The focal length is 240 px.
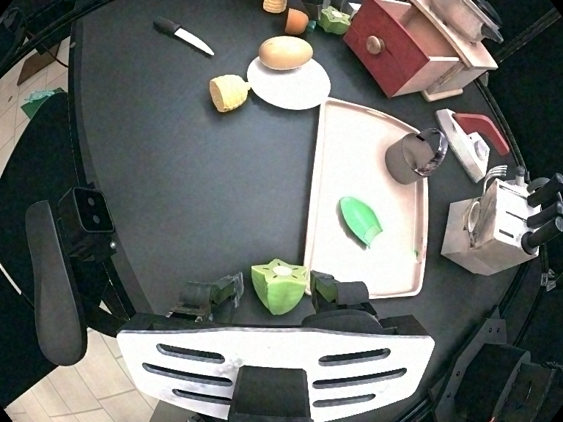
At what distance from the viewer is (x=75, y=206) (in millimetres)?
142

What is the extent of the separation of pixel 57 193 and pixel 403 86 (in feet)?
2.222

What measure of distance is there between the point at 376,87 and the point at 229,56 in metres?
0.202

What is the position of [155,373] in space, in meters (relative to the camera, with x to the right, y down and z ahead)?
(-0.060, 0.077, 0.082)

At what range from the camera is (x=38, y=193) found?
1.125 ft

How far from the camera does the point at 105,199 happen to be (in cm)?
18.6

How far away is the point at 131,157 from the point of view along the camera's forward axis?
0.669 feet

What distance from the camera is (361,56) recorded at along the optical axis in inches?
10.38

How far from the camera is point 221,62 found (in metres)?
0.240

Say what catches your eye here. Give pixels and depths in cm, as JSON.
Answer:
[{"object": "brown oval toy", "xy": [285, 56], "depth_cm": 21.5}, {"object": "red toy box", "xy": [437, 51], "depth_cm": 24.5}, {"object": "toy spoon", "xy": [470, 220], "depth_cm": 20.0}, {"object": "green toy", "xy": [281, 286], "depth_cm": 17.4}, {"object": "yellow toy food", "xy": [223, 94], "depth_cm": 19.7}]

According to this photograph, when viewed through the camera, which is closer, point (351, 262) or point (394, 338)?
point (394, 338)

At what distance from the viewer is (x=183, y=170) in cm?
21.2

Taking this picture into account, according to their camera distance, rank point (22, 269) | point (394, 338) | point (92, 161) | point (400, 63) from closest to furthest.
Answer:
point (394, 338)
point (92, 161)
point (400, 63)
point (22, 269)

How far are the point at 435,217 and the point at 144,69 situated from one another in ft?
1.368

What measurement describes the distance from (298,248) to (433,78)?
0.989ft

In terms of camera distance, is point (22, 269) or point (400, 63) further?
point (22, 269)

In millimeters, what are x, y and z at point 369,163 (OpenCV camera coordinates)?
(99, -54, 251)

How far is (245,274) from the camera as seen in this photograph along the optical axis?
8.21 inches
